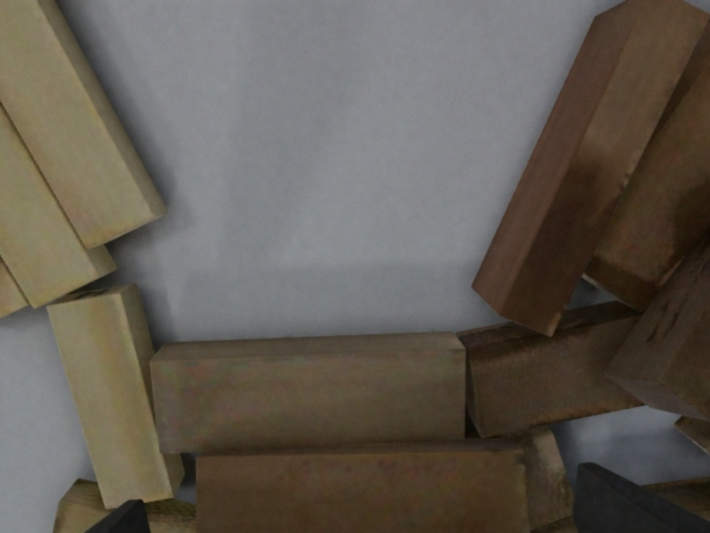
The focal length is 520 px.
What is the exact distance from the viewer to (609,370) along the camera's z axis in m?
0.11

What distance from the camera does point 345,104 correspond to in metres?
0.12

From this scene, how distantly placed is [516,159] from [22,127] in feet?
0.35

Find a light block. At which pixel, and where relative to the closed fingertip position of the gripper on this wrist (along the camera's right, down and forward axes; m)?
(77, 106), offset (-0.058, -0.081, -0.001)

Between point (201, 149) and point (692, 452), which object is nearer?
point (201, 149)

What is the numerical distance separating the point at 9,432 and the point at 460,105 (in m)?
0.13

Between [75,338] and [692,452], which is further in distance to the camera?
[692,452]

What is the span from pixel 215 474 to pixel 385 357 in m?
0.04

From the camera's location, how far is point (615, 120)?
99 mm

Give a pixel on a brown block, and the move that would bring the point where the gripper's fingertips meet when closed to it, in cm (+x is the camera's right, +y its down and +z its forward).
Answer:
(259,373), offset (-2.3, -2.5, 0.9)

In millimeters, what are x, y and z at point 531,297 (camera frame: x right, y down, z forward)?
(35, 6, 105)

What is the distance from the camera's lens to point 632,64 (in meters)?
0.10

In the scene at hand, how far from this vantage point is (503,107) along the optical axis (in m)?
0.12

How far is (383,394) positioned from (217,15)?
9.1 cm

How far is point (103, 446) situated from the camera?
12.0 centimetres

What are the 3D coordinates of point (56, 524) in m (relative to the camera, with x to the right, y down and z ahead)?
(-0.071, 0.061, 0.123)

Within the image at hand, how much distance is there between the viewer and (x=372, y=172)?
0.12 m

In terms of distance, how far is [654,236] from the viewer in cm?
11.3
